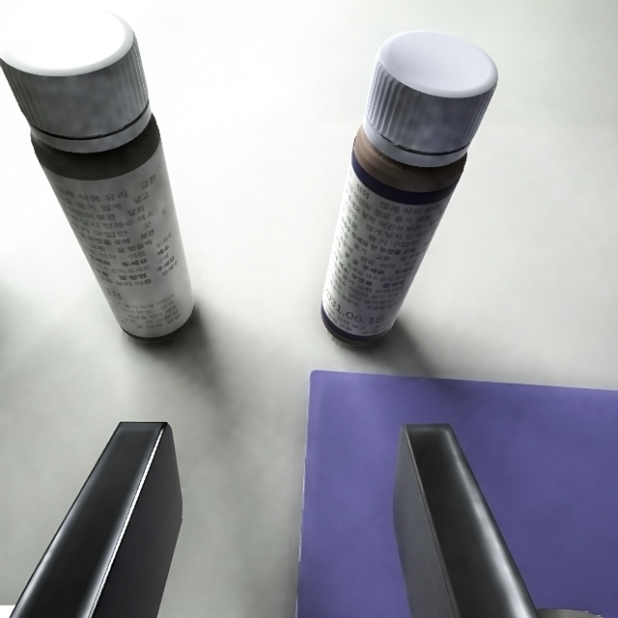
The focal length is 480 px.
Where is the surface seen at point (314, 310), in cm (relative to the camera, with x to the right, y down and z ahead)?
(0.2, 0.0, 14.5)

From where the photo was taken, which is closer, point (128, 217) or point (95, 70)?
point (95, 70)

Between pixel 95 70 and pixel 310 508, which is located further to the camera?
pixel 310 508

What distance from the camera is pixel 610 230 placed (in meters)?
0.176

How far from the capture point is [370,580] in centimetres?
10.5

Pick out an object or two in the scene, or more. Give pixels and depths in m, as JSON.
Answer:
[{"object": "white bottle", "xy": [392, 197], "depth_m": 0.090}]

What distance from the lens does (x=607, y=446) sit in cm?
12.7

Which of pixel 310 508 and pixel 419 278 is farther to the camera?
pixel 419 278

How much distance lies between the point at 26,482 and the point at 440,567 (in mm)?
101

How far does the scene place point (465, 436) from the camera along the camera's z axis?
0.409 feet

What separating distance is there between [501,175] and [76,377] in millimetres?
163

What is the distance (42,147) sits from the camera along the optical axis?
0.265 feet

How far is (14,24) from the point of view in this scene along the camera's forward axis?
0.241 ft

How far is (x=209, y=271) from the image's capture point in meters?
0.148

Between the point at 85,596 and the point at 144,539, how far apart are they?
1.4cm

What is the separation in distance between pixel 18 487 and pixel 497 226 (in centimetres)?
16.3

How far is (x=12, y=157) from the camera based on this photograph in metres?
0.165

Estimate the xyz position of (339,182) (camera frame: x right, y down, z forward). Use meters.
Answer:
(0.011, -0.046, 0.175)
